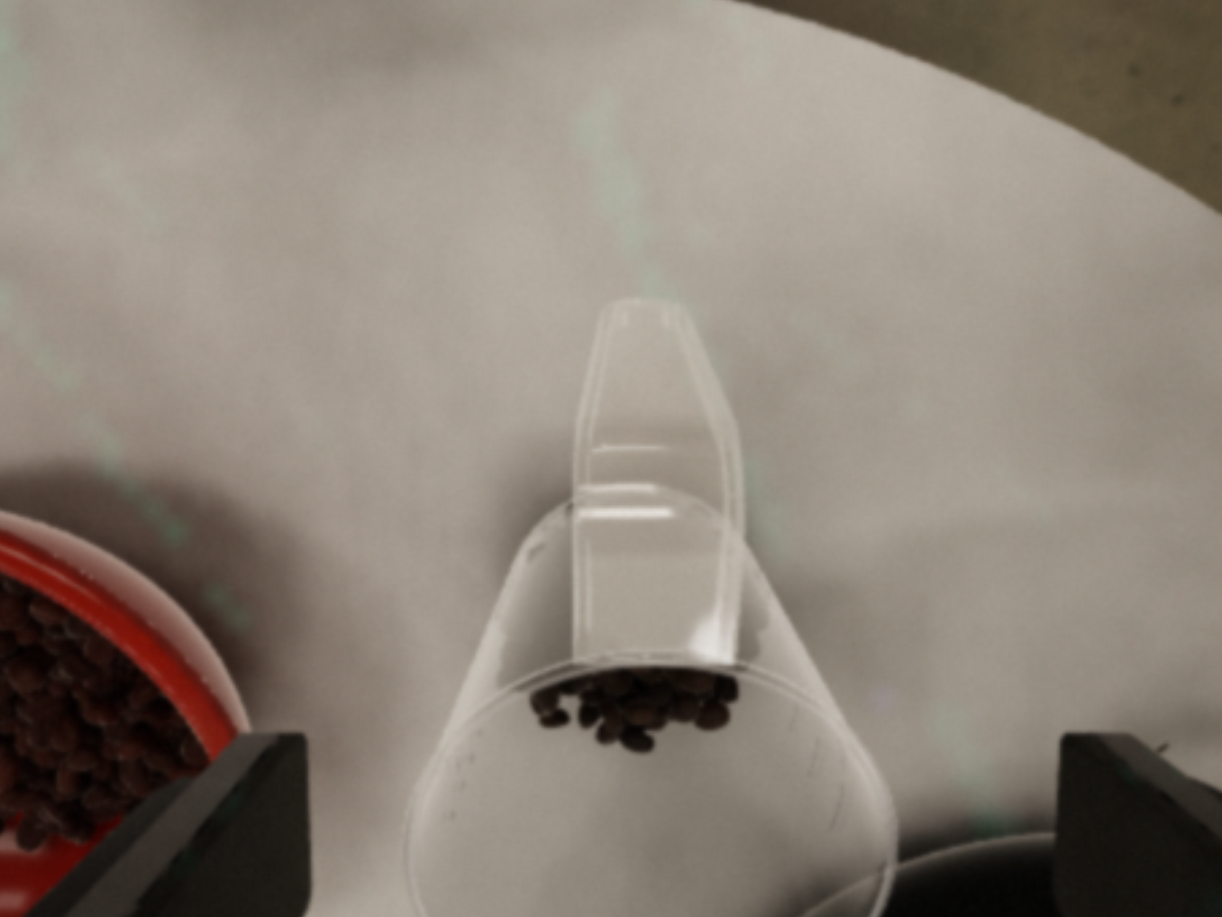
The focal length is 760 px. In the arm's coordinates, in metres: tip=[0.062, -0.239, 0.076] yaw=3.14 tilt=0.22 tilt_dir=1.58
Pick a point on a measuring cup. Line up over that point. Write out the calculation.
Measuring cup: pixel (574, 888)
Going straight down, the gripper lands at: (649, 546)
Error right in the picture ≈ -0.016 m
Error up in the picture ≈ -0.068 m
Picture right, in the arm's axes = (cos(yaw), sin(yaw)) = (cos(3.14), sin(3.14)) = (-1.000, 0.002)
Picture up, in the arm's axes = (-sin(yaw), cos(yaw)) = (-0.002, -1.000)
Move = error right * picture right + error up * picture up = -0.016 * (-1.000, 0.002) + (-0.068) * (-0.002, -1.000) = (0.016, 0.068) m
New position = tip + move = (0.062, -0.239) + (0.016, 0.068) = (0.078, -0.171) m
Distance to move = sqrt(0.016^2 + 0.068^2) = 0.070 m
Lined up already (within 0.02 m)? 0.070 >= 0.02, so no
